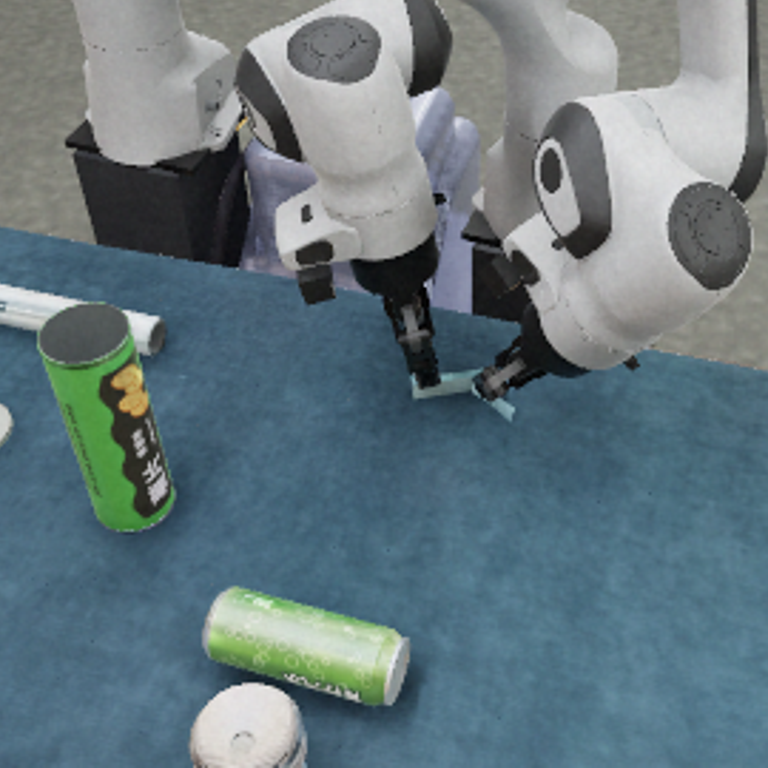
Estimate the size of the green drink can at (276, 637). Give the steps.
True size ≈ 15.3 cm
Edge pixels: (206, 617), (404, 674)
Apparent size = √((404 - 206)² + (674 - 617)²) = 206 px
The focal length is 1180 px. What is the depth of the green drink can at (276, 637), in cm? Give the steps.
Depth = focal length × true size / apparent size = 1180 × 15.3 / 206 = 87.6 cm
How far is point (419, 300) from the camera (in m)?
1.009
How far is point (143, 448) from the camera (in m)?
0.938
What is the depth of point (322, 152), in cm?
87.0
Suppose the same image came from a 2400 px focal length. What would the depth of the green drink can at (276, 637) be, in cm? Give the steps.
Depth = focal length × true size / apparent size = 2400 × 15.3 / 206 = 178.3 cm
